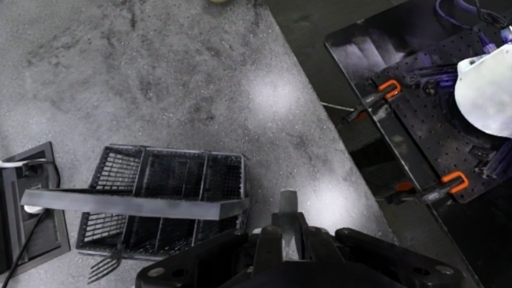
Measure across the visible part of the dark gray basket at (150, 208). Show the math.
Physical span ≈ 15.6 cm
Edges: (131, 260), (138, 145)
Span in pixels = sqrt((138 - 131)^2 + (260 - 145)^2) = 115 px
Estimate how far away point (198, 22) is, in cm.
53.4
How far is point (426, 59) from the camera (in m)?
0.48
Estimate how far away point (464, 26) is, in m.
0.47
